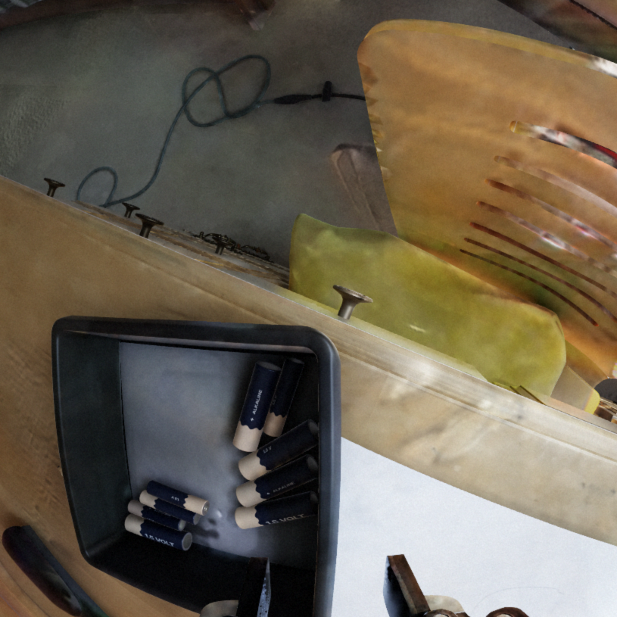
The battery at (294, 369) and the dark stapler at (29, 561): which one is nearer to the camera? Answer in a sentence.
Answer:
For the battery at (294, 369) versus the dark stapler at (29, 561), closer to the camera is the battery.
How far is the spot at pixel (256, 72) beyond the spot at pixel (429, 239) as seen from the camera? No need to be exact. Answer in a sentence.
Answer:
Taking the spot at pixel (429, 239) as the reference, the spot at pixel (256, 72) is farther away by 60 centimeters.
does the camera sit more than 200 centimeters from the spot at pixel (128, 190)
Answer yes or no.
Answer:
no
